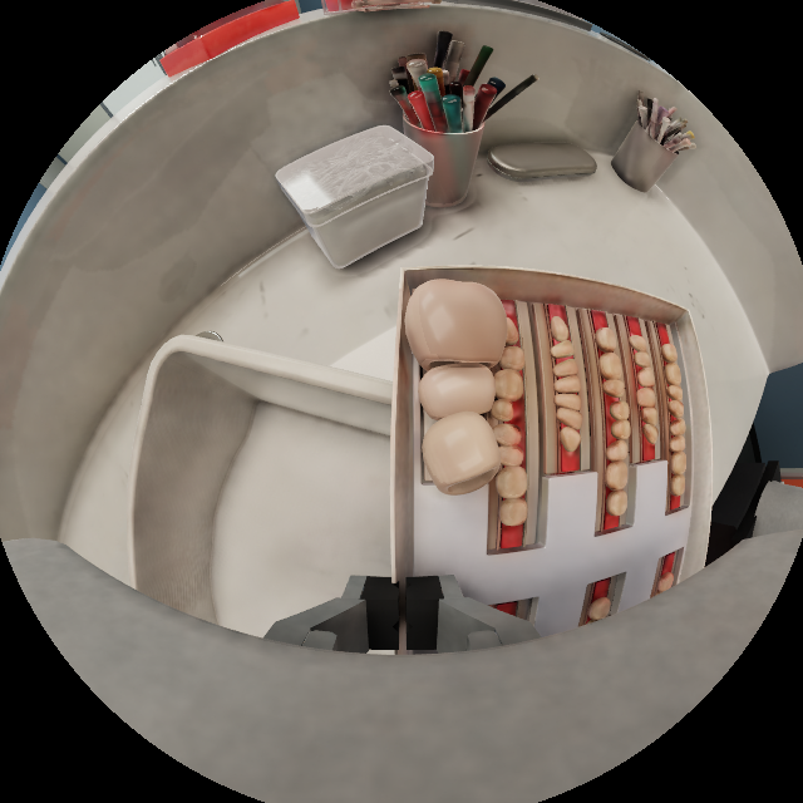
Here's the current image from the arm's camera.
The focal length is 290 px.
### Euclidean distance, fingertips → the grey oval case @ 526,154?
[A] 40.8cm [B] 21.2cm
A

